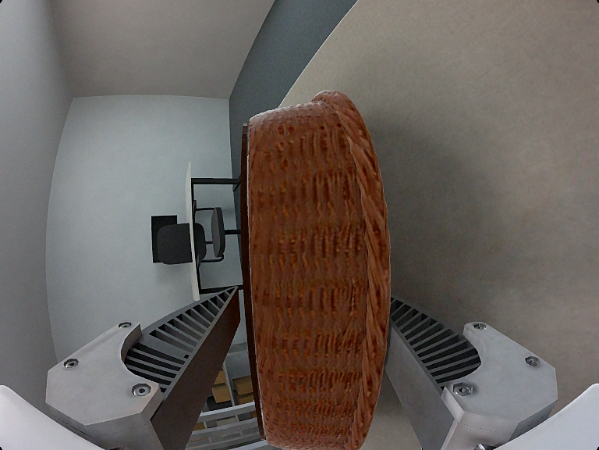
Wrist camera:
depth to pixel (x=423, y=154)	6.5 inches
the brown wicker basket seen at (x=292, y=191) distance from viewpoint	4.9 inches
pixel (x=402, y=201) vs pixel (x=278, y=366) depth delta	2.6 inches
